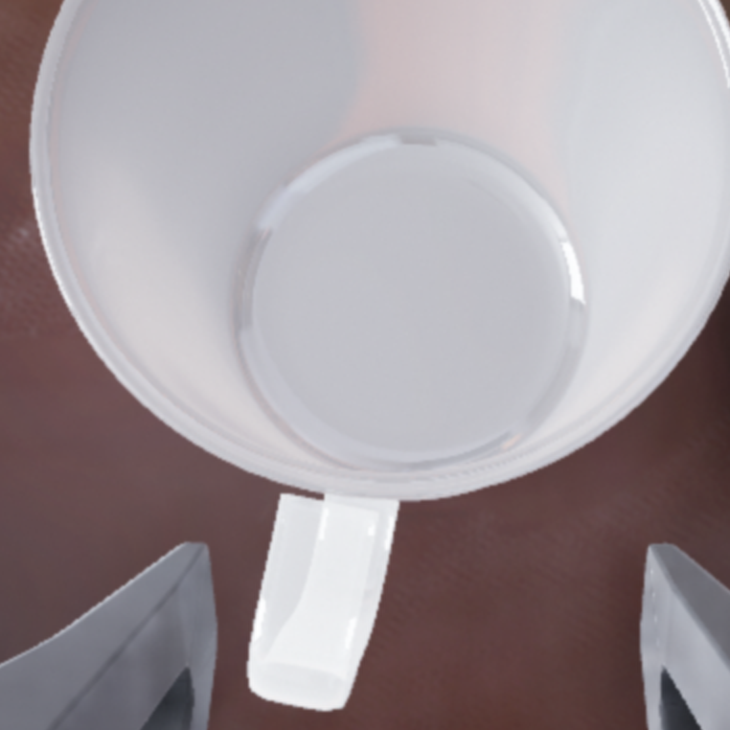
Prompt: how far apart the small clear cup at pixel (279,122) and the surface at (655,480)
In m, please. Digits only.
Response: 0.082

Prompt: how far apart the surface at (90,557) and the surface at (162,534)
In m, please. Digits only.
Response: 0.012

Prompt: how far apart the surface at (7,254) and the surface at (260,726)
In m, please. Digits only.
Response: 0.087

Prompt: how far apart the surface at (712,496) and the surface at (551,693)
In m, please. Digits only.
Response: 0.041

Prompt: i need the depth for the small clear cup at pixel (279,122)
In m, please. Digits only.
Response: 0.206

Prompt: Please tell me the depth of the surface at (7,254) as seen from the camera. In m, please. Digits only.
Response: 0.233

Prompt: How far away from the viewer does the surface at (712,496) sit? In m, please. Digits only.
Response: 0.220

Prompt: Depth reading at the surface at (551,693)? In m, please. Digits only.
Response: 0.217

